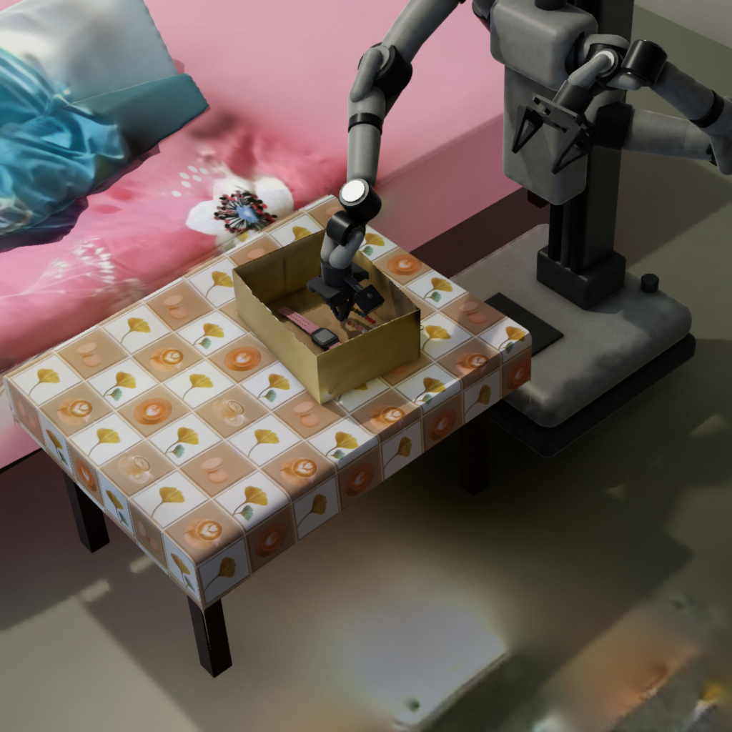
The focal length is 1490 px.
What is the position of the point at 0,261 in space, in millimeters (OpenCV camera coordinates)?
(-732, -210, 2981)

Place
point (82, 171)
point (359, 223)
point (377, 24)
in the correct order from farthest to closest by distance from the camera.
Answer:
point (377, 24), point (82, 171), point (359, 223)

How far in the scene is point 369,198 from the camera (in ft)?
8.749

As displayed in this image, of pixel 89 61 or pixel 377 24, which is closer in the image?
pixel 89 61

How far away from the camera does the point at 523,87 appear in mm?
2878

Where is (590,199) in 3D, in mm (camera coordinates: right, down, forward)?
(467, -348, 3100)

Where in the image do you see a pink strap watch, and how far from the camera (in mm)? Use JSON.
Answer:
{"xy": [321, 337], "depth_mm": 2822}

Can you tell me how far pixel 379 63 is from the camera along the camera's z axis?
2.769 m

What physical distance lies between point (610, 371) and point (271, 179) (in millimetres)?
828

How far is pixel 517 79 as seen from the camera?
288.0 centimetres

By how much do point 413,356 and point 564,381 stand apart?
1.515 feet

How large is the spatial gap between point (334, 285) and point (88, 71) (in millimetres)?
926

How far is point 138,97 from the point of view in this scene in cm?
328.9

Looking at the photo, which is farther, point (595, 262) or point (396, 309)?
point (595, 262)

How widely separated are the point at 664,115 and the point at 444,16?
45.5 centimetres

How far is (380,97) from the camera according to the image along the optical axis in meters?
2.777

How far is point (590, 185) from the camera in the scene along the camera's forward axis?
3.076 meters

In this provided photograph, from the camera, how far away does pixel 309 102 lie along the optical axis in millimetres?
3412
